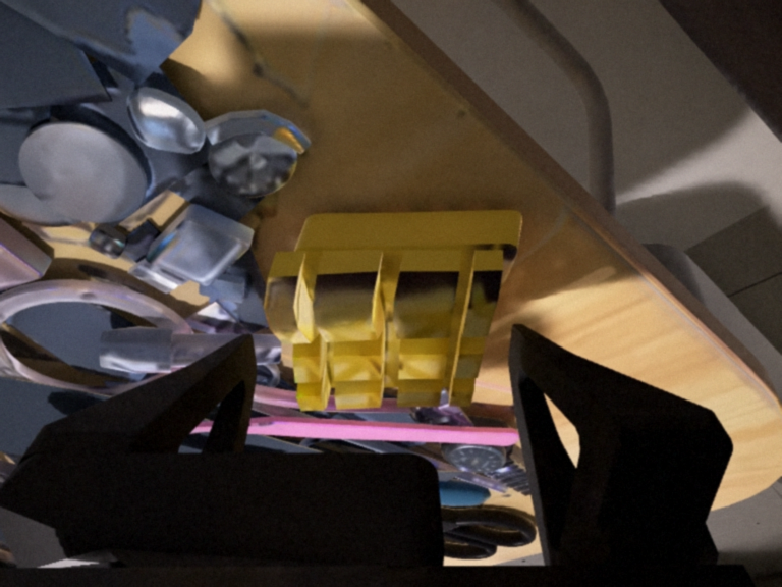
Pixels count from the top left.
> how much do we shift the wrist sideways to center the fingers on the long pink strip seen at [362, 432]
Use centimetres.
0.8 left
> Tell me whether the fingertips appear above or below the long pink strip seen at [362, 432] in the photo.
above
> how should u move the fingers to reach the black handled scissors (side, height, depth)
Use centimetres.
3.9 right, then 17.6 down, then 7.5 forward
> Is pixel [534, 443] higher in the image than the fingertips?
no
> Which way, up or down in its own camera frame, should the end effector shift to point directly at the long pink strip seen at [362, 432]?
down
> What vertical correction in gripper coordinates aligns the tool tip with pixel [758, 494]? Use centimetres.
22.2 down
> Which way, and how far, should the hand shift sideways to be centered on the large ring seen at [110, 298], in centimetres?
8.0 left
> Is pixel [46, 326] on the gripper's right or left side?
left
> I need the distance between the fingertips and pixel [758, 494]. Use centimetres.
36.0
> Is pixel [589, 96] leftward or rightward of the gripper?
right
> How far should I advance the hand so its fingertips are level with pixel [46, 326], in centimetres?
1.5
